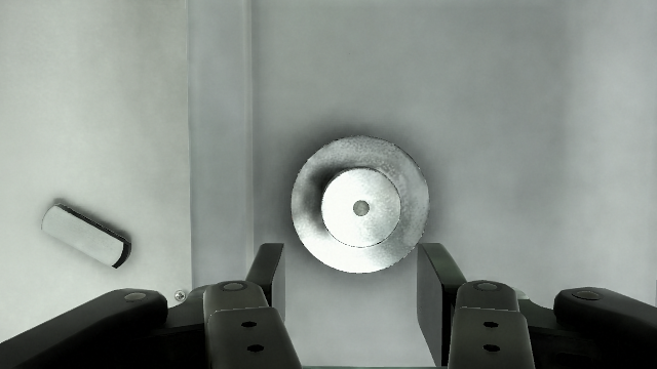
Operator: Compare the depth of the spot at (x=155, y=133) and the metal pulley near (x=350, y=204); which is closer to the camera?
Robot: The metal pulley near (x=350, y=204).
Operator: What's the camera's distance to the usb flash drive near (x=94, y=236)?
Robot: About 0.380 metres.
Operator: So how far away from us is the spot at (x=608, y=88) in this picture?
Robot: About 0.208 metres.
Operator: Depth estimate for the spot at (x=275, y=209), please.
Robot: About 0.211 metres.
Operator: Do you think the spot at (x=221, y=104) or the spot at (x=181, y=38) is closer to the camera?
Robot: The spot at (x=221, y=104).
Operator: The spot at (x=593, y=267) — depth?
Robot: About 0.215 metres.
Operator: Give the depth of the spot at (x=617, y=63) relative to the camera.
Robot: About 0.207 metres.
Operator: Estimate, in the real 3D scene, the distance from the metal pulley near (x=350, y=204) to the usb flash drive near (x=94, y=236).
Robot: About 0.238 metres.
